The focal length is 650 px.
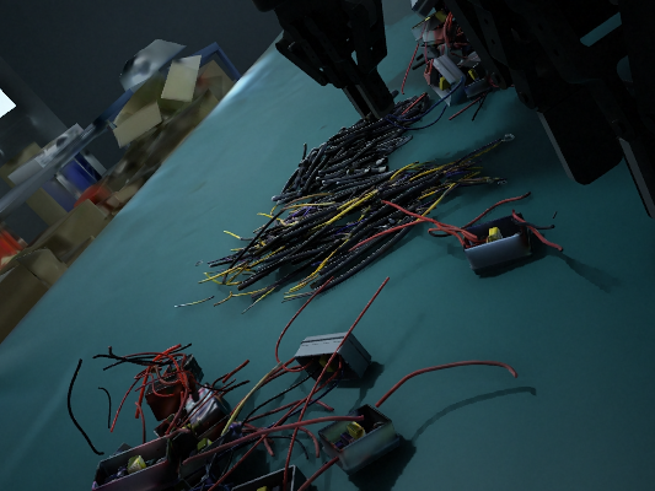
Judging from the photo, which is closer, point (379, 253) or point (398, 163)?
point (379, 253)

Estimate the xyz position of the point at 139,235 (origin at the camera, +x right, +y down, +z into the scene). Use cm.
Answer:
(-30.8, -1.7, 105.7)

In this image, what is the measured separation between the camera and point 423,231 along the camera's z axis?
516 millimetres

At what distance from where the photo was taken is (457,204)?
0.517 m

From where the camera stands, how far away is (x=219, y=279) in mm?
696

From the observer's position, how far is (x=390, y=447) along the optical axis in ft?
1.129

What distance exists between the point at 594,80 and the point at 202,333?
18.95 inches

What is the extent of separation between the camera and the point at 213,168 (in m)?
1.112

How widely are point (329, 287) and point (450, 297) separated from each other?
0.130 metres

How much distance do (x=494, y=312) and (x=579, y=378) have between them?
0.266 feet

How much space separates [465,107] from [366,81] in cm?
16.5

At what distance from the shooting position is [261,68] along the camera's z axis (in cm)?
166.6

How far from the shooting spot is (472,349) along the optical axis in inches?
14.82

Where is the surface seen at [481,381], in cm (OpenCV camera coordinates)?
(8.3, 7.4, 35.3)

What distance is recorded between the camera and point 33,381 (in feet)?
2.610

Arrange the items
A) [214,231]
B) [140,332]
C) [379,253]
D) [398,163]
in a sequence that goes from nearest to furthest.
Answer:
[379,253] < [398,163] < [140,332] < [214,231]

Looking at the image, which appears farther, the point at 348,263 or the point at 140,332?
the point at 140,332
